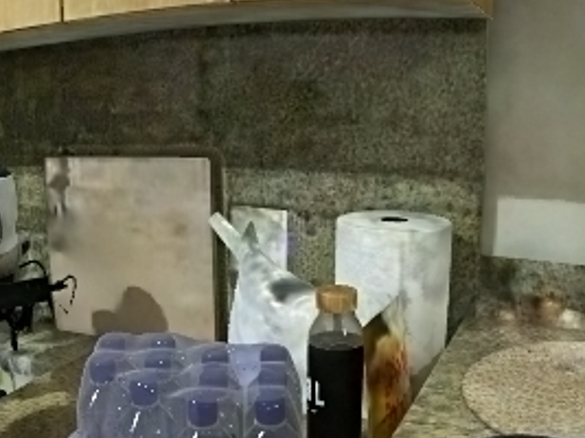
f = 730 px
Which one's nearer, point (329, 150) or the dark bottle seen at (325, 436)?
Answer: The dark bottle seen at (325, 436).
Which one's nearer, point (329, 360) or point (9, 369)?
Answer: Point (329, 360).
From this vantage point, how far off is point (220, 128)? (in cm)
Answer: 124 cm.
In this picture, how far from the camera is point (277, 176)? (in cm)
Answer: 122 cm.
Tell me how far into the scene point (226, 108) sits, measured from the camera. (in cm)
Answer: 123 cm.
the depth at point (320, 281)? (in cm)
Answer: 122 cm.
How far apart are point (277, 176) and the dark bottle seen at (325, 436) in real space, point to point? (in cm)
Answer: 48 cm.
